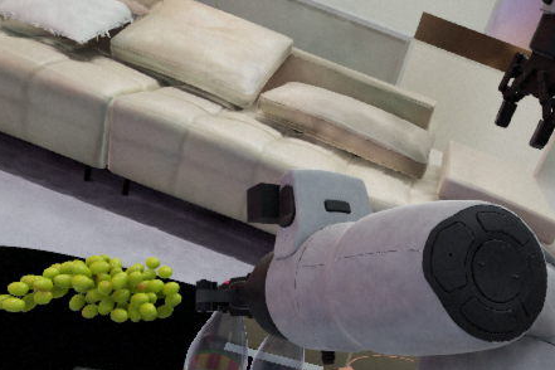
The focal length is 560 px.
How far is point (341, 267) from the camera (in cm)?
31.2
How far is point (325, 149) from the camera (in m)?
2.243
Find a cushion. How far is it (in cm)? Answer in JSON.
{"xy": [200, 56], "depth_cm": 228.1}
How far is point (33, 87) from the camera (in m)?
1.959
